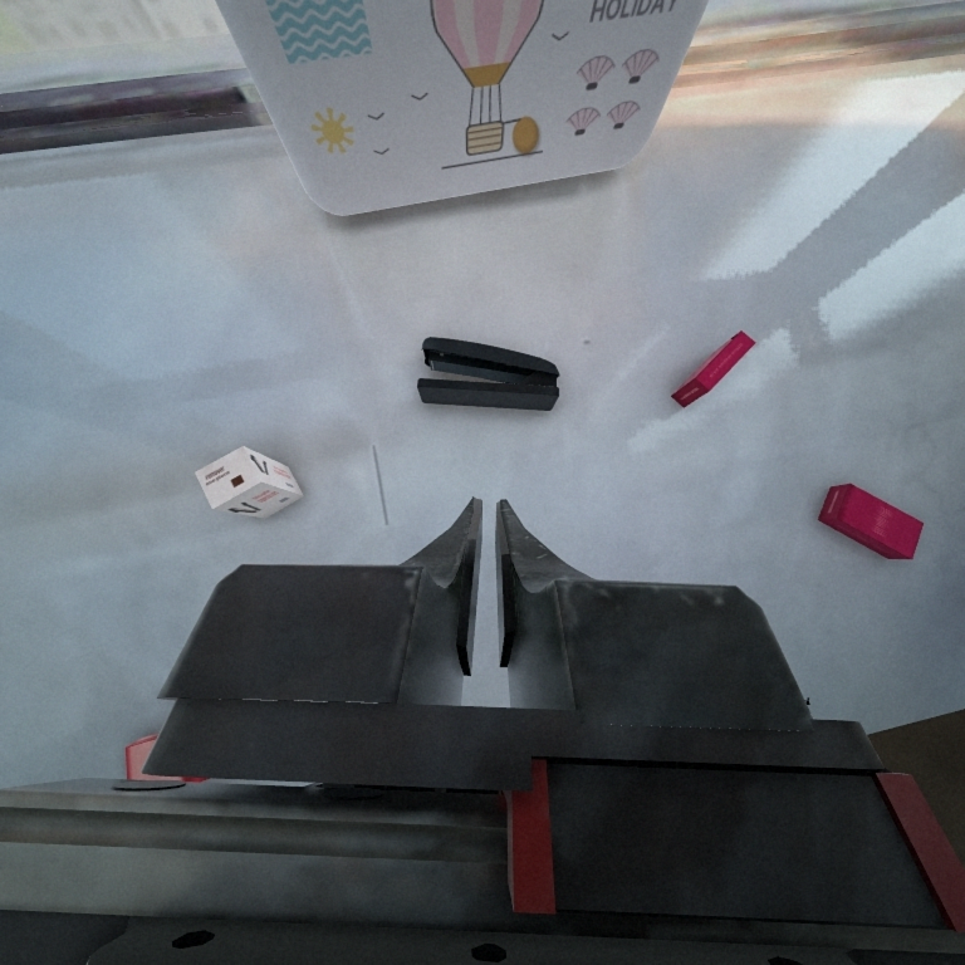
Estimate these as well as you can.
1. How much is the width of the staple box at (896,540)? Answer in centimetres. Tell me briefly.
The staple box at (896,540) is approximately 4 centimeters in width.
2. How much is the width of the white box at (240,483)? Answer in centimetres. Tell me briefly.
The white box at (240,483) is approximately 7 centimeters in width.
3. quick check: the staple box at (896,540) or the white box at (240,483) closer to cam? Use a full sentence.
Looking at the staple box at (896,540) and the white box at (240,483), the camera sits closer to the white box.
